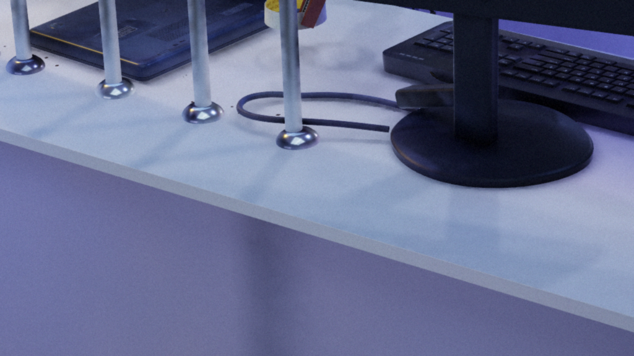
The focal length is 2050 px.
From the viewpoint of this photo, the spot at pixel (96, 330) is 2.67 m away.
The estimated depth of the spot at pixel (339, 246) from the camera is 2.35 m.
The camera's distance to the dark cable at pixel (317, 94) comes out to 2.59 m.
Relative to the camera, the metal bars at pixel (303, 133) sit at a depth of 2.47 m.
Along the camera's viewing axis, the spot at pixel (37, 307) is 2.72 m out.
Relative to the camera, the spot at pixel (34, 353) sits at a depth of 2.76 m.
